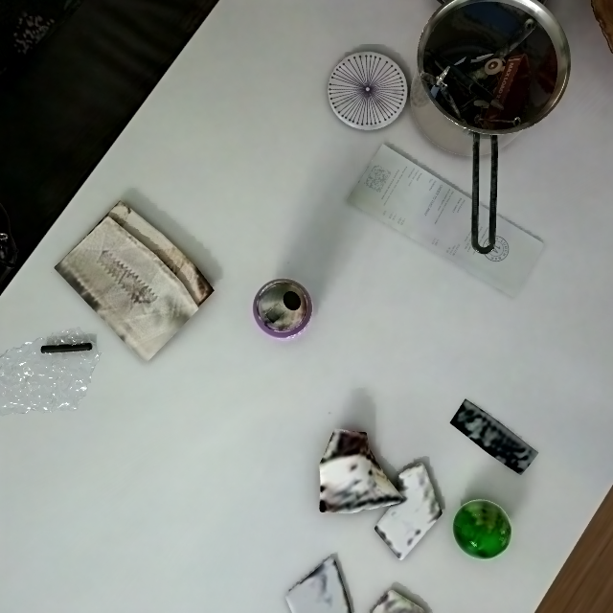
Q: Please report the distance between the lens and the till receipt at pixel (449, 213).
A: 75.3 cm
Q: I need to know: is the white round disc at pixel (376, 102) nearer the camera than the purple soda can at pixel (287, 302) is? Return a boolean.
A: False
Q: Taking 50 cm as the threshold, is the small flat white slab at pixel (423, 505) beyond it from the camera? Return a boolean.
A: True
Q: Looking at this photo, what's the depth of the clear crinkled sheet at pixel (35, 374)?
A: 72.3 cm
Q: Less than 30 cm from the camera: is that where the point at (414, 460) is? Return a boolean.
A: False
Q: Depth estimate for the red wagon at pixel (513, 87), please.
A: 74.7 cm
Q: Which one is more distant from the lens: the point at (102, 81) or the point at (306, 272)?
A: The point at (102, 81)
